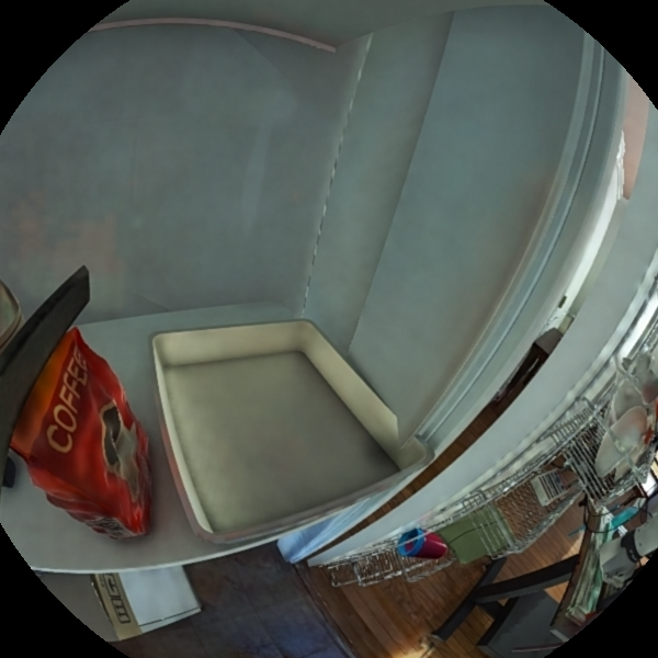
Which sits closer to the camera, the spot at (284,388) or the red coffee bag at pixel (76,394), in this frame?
The red coffee bag at pixel (76,394).
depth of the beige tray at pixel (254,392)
Approximately 24.6 centimetres.
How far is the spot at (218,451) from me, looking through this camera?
Approximately 18.7 centimetres.
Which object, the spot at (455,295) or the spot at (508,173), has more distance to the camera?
The spot at (455,295).
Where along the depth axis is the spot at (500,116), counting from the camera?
Approximately 9.3 centimetres.
